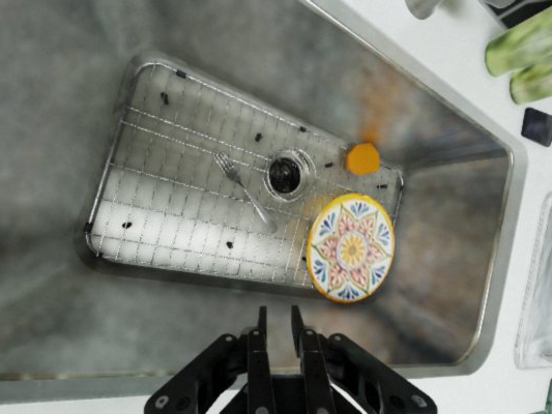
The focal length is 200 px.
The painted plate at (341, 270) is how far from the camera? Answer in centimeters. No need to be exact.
50 cm
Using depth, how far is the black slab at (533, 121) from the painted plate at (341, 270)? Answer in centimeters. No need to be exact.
45 cm
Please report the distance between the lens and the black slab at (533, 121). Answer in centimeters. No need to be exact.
38 cm
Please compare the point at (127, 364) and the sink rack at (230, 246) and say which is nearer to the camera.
the point at (127, 364)
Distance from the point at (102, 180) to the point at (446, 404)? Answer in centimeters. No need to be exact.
66 cm
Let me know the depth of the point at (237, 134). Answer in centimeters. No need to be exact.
43 cm
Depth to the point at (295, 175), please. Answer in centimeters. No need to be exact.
50 cm
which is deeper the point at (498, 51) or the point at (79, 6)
the point at (498, 51)
